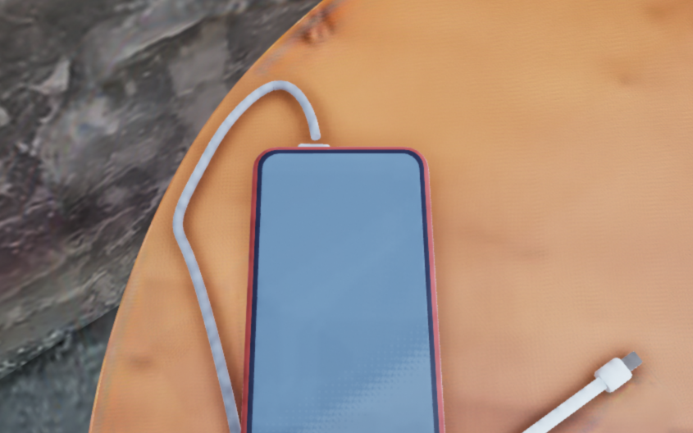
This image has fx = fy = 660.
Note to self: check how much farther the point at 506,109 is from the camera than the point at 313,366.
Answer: about 9.5 cm
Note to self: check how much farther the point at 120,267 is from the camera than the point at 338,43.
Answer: about 45.2 cm
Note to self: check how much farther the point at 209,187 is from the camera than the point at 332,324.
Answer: about 6.7 cm
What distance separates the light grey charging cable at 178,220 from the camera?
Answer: about 31.6 cm
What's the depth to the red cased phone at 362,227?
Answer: about 27.7 cm
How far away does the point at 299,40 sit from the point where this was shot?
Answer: about 36.3 cm
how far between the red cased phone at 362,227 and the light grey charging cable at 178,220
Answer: about 9.6 cm
